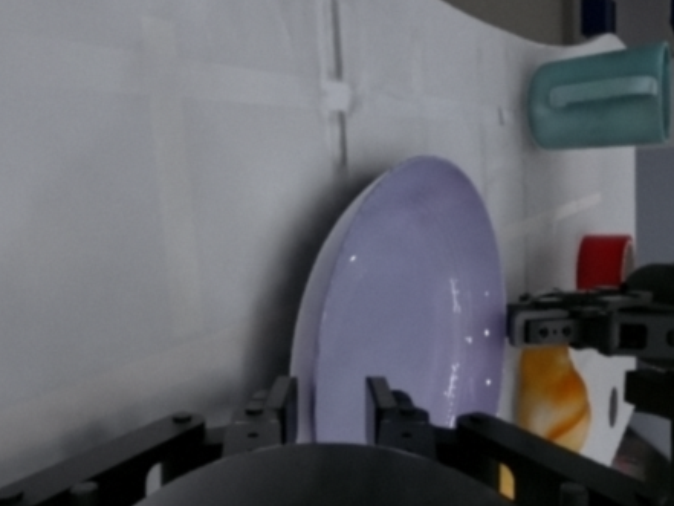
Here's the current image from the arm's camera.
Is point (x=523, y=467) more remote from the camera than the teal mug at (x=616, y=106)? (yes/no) No
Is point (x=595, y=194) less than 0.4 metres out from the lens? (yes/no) No
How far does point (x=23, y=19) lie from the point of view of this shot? Approx. 14.4 centimetres
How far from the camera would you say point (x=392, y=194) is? Approx. 28.2 centimetres
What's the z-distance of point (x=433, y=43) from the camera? Approx. 33.2 centimetres
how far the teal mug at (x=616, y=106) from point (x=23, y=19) Approx. 40.6 centimetres
